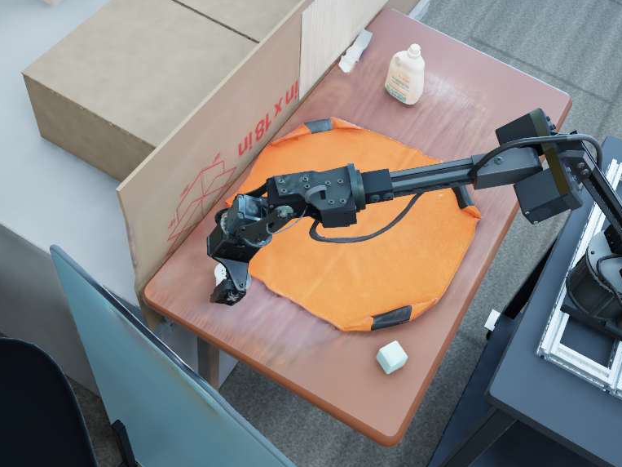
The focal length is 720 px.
Of the light blue cube at (387,359) and the white bottle at (407,79), the more distant from the viewpoint is the white bottle.
Looking through the camera, the surface at (433,448) is about 1581 millimeters away.
Between the surface at (324,251) and the surface at (341,104), the object deeper in the scene is the surface at (341,104).
Between the surface at (377,438) and the surface at (510,188), the one closer to the camera is the surface at (377,438).
Between the white bottle at (407,79) and the light blue cube at (387,359), the distance is 432 millimeters.
Measured from the camera, the surface at (329,96) is 1078 millimeters away.
